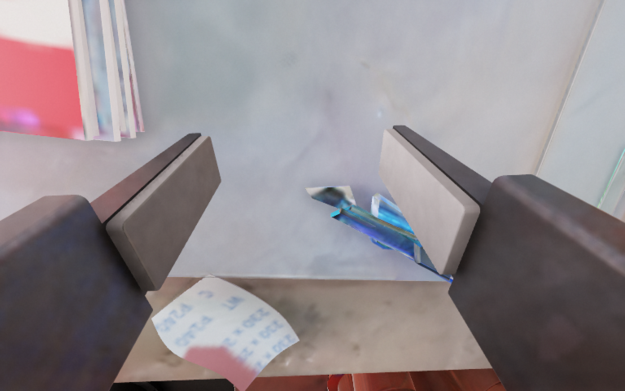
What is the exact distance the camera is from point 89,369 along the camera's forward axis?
3.7 centimetres

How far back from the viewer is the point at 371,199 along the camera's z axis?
0.553 ft

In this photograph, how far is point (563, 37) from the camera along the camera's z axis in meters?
0.153

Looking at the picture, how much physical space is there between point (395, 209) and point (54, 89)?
0.585 ft

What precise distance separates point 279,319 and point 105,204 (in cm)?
17.9

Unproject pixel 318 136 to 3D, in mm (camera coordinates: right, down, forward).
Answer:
(4, -36, 151)

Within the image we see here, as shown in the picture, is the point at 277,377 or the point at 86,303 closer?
the point at 86,303

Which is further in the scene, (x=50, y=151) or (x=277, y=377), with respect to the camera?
(x=277, y=377)

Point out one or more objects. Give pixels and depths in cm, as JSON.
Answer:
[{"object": "thin square", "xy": [109, 99], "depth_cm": 11.0}]

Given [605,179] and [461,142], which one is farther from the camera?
[605,179]

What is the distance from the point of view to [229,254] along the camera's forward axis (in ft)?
0.547

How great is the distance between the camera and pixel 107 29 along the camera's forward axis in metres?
0.104

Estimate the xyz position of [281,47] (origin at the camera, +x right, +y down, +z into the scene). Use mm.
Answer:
(-17, -81, 134)

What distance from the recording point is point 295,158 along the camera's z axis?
0.153 meters

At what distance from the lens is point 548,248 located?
31 mm

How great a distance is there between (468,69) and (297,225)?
145mm

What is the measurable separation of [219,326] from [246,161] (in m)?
0.138

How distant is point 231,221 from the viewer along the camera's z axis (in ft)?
0.525
